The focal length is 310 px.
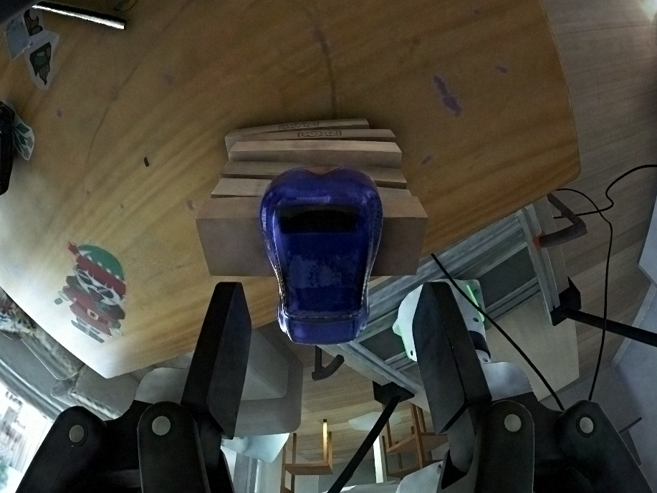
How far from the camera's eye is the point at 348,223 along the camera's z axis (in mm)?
72

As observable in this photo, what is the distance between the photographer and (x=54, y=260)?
21.7 centimetres

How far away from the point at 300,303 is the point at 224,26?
0.143m

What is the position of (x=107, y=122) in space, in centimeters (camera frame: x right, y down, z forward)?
(-14.0, -7.8, 15.1)

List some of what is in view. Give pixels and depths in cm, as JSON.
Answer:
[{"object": "thin strip", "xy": [60, 9], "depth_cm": 9.4}, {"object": "wooden block", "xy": [260, 150], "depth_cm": 12.5}, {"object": "blue toy car", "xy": [326, 219], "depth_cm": 7.1}]

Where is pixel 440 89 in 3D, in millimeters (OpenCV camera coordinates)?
(63, -86, 149)

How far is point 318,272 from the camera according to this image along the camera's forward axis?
0.264 feet

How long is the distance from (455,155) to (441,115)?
1.07 inches

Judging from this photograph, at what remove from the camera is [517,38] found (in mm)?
126

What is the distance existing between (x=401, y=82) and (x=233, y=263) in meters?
0.126

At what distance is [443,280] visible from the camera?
507 mm

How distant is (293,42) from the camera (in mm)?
134

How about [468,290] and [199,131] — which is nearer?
[199,131]

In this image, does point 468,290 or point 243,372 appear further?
point 468,290

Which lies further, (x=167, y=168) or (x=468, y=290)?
(x=468, y=290)

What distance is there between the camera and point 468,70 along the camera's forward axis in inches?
5.56

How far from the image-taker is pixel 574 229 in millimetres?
409
